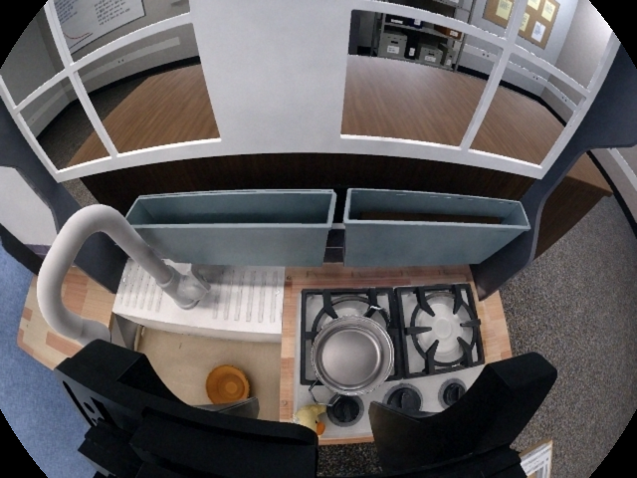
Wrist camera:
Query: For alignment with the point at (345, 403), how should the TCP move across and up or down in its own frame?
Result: 3.5 cm right; 12.2 cm down
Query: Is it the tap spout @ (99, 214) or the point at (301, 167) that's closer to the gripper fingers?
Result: the tap spout @ (99, 214)
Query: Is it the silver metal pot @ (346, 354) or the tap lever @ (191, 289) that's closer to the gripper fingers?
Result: the silver metal pot
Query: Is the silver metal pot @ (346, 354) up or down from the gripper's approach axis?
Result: down
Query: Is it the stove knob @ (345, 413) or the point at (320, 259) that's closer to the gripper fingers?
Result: the stove knob @ (345, 413)
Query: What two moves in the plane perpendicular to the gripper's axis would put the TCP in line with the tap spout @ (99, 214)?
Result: 19.5 cm left; 11.6 cm up
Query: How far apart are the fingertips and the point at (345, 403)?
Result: ~16.4 cm
